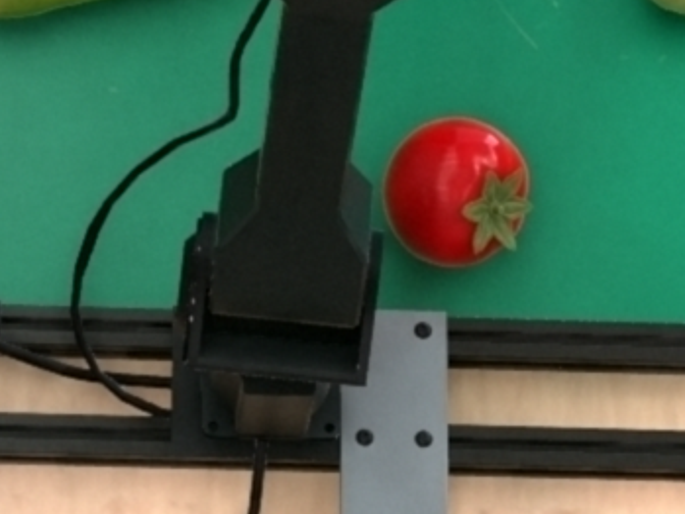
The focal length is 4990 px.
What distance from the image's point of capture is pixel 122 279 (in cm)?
239.6

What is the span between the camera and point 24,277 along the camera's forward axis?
2.393 meters

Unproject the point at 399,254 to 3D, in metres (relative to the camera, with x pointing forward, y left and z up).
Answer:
(2.413, -0.028, 0.001)

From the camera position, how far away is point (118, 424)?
2353mm

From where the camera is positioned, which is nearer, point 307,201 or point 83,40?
point 307,201

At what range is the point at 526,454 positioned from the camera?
2363 mm

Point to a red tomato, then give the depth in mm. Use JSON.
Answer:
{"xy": [448, 203], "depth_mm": 2354}

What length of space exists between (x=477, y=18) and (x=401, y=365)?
197mm

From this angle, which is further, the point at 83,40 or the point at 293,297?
the point at 83,40

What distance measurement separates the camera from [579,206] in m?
2.429

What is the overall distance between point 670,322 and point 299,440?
0.640 ft

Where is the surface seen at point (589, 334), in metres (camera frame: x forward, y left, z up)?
(2.389, -0.119, -0.037)

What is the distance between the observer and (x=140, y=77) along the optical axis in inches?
95.92

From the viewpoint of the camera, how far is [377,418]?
7.741 feet

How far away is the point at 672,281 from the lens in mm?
2419

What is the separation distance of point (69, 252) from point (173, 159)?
0.070 meters

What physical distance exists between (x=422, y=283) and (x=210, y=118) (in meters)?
0.133
